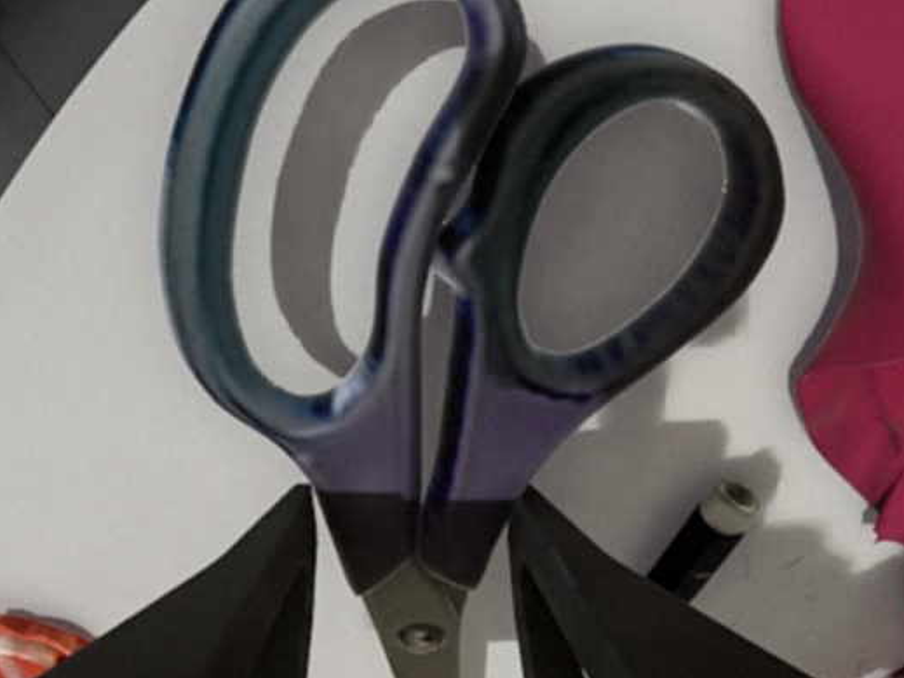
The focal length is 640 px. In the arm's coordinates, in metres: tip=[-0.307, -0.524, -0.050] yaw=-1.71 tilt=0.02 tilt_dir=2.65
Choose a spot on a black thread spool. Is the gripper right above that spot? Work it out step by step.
Black thread spool: at (718, 518)
Going straight down, the gripper lands at: (412, 425)
Gap right in the image ≈ 0.076 m
Gap up in the image ≈ -0.023 m
Image right, in the arm's axes = (cos(yaw), sin(yaw)) = (cos(-1.71), sin(-1.71)) = (-0.139, -0.990)
Image up, in the arm's axes = (-sin(yaw), cos(yaw)) = (0.990, -0.139)
Move = gap right * image right + gap up * image up = 0.076 * (-0.139, -0.990) + (-0.023) * (0.990, -0.139) = (-0.033, -0.072) m
Goal = tip + move = (-0.307, -0.524) + (-0.033, -0.072) = (-0.340, -0.596) m
Distance to move = sqrt((-0.033)^2 + (-0.072)^2) = 0.079 m
Lined up (within 0.02 m)? 0.079 >= 0.02, so no
